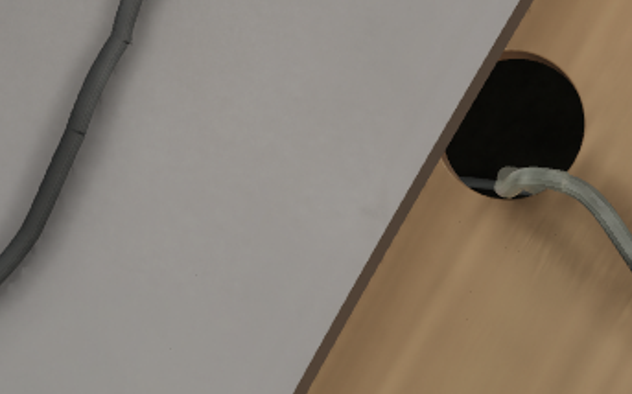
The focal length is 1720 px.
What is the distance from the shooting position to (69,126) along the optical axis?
56.5cm

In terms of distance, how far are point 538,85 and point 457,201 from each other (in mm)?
639

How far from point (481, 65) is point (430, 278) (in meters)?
0.072

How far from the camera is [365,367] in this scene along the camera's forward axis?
1.848ft

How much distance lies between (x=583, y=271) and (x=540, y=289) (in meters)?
0.015

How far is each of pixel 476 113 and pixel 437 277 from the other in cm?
64.4

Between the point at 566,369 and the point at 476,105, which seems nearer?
the point at 566,369

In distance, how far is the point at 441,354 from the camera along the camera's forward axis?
55.8cm

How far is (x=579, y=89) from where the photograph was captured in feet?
1.822

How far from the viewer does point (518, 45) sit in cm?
56.1

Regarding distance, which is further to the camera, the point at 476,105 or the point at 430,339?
the point at 476,105

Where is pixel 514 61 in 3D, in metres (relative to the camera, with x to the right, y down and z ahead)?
(0.139, -0.094, 1.192)

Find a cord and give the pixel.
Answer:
(533, 175)

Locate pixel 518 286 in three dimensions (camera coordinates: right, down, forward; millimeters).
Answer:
(66, 29, 554)

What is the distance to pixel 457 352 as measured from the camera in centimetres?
55.7

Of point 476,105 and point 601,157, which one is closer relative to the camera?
point 601,157

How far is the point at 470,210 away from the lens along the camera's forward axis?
0.560 metres

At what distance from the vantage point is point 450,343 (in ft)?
1.829
